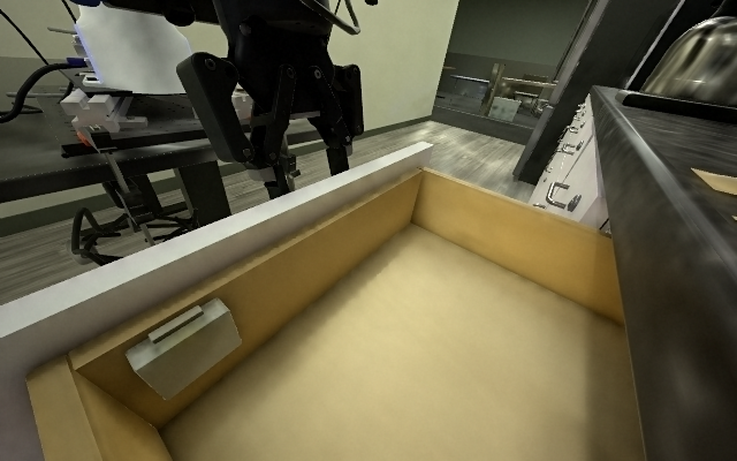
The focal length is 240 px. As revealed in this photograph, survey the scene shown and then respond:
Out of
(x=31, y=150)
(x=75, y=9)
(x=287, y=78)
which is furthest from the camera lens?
(x=75, y=9)

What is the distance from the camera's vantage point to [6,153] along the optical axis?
1.035 ft

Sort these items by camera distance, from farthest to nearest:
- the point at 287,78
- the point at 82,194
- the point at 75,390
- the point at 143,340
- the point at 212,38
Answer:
1. the point at 212,38
2. the point at 82,194
3. the point at 287,78
4. the point at 143,340
5. the point at 75,390

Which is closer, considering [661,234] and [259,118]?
[661,234]

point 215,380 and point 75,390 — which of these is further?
point 215,380

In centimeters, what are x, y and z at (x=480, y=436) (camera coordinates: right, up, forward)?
(7.4, -13.6, 16.0)

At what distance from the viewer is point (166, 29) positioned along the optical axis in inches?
15.96

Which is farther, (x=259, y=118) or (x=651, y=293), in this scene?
(x=259, y=118)

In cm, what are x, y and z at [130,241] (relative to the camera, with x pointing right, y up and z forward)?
(-120.6, -5.5, 122.6)

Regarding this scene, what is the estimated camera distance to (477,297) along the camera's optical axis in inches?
9.98

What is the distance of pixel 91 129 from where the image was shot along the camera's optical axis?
0.292 meters

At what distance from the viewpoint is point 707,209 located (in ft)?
0.339

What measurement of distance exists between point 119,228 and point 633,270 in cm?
59.6

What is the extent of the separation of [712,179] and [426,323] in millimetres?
200

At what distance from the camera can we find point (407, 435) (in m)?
0.156

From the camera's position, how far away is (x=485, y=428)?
164 mm

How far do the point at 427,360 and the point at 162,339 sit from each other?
0.175 m

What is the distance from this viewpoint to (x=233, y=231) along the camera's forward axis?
0.470 ft

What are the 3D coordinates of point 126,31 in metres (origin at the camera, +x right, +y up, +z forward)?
(-0.371, 0.304, 0.370)

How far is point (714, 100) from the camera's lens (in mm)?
446

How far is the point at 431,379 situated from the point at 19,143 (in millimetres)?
613

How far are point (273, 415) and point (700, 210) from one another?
247 millimetres

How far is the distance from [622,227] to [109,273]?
276mm
